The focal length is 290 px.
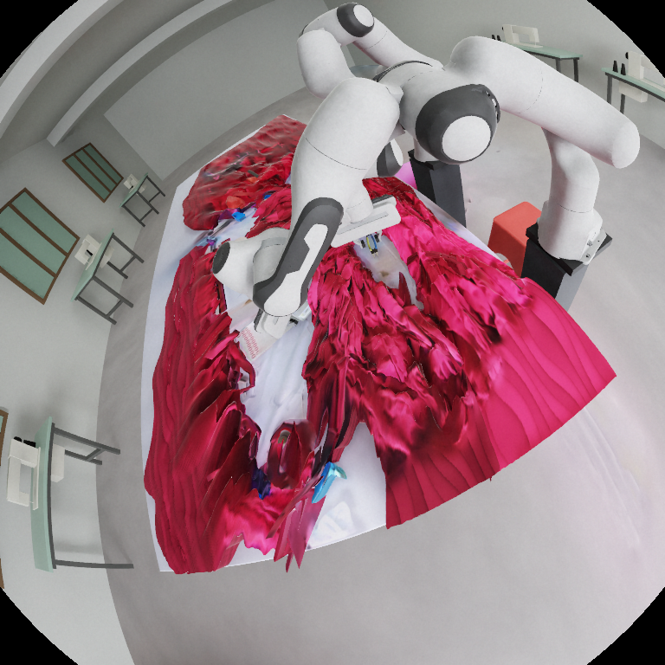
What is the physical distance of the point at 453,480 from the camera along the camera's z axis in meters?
0.399

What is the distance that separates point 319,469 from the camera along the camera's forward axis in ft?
1.637

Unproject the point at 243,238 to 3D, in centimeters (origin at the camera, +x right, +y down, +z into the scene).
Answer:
(-23.4, -24.8, 70.9)

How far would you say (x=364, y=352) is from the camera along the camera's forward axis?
1.912ft

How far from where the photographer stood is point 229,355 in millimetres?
772

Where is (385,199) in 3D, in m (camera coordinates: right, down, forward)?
(0.133, -0.332, 0.660)

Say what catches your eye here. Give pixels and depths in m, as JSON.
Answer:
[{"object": "blue clip", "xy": [332, 474], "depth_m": 0.504}]

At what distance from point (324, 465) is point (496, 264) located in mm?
590

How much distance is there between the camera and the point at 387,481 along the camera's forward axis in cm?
42.1

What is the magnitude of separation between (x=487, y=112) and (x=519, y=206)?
1.009 metres

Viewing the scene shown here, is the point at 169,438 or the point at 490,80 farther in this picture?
the point at 169,438

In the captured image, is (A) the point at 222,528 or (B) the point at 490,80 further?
(A) the point at 222,528

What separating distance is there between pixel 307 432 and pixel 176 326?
0.677m

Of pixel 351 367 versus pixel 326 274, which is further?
pixel 326 274

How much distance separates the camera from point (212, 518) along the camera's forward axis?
515mm

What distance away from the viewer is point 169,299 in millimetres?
1091

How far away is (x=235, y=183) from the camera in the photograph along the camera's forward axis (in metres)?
1.396

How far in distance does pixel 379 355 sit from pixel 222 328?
47.7 centimetres
